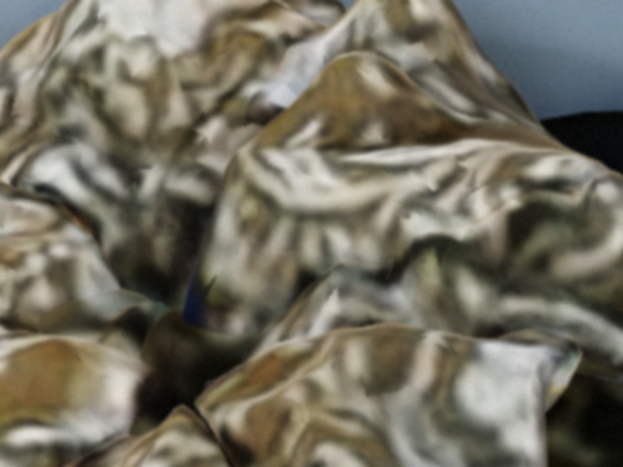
Question: What's the camera's distance to the spot at (226, 243)?
Options: 122.5 centimeters | 25.3 centimeters | 55.7 centimeters
Answer: 55.7 centimeters

Question: I'd like the distance from the camera to the patterned scrunchie at (285, 249).
Options: 108.6 centimeters | 55.2 centimeters | 213.8 centimeters
Answer: 55.2 centimeters

Question: If you measured straight from the patterned scrunchie at (285, 249) to the spot at (146, 412) with a ruler, what would you get?
Options: 4.6 centimeters | 2.2 centimeters
Answer: 2.2 centimeters

Question: Looking at this photo, what's the depth of the spot at (596, 170)?
Options: 11.3 centimeters | 24.8 centimeters | 54.3 centimeters
Answer: 54.3 centimeters

Question: Tell me how far it is between the spot at (241, 423) and the spot at (283, 254).
Options: 4.8 centimeters | 3.3 centimeters | 6.9 centimeters | 2.3 centimeters
Answer: 2.3 centimeters

Question: How long would a straight line from the spot at (596, 170) to the spot at (226, 243) be?
Options: 4.1 centimeters | 2.1 centimeters | 7.9 centimeters
Answer: 4.1 centimeters

Question: Need depth of the spot at (344, 464) from the camera.
Options: 26.5 centimeters | 52.4 centimeters
Answer: 52.4 centimeters

Question: How far is the spot at (241, 423) from where the picture was taken?
Options: 6.8 centimeters | 13.5 centimeters | 27.0 centimeters | 53.8 centimeters
Answer: 53.8 centimeters

